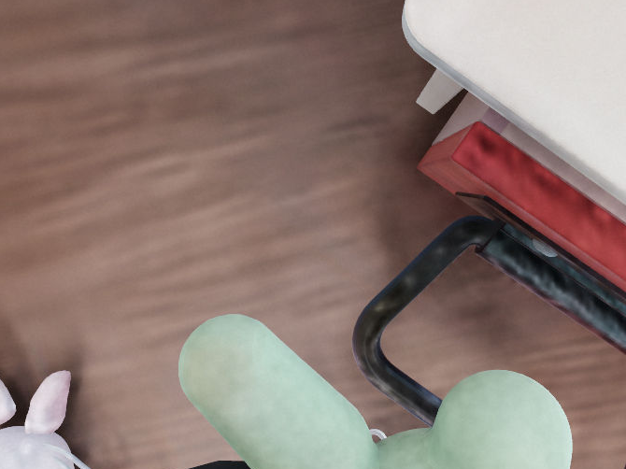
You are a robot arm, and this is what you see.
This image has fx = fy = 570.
So how far away from us is the surface at column 608, row 163 in this picture? Approx. 9.9 cm
How far off is the surface at column 370, row 320 from whoever took this picture? Approx. 16.0 cm
What distance separates the surface at column 209, row 35 from the camera? Approx. 20.2 cm
distance from camera to the surface at column 469, row 395? Approx. 5.8 cm
What is the depth value of the surface at column 186, row 46? Approx. 20.3 cm
camera to the surface at column 615, row 414 distance pls Approx. 20.2 cm
What distance separates the surface at column 48, row 94 from the camera? Approx. 20.9 cm
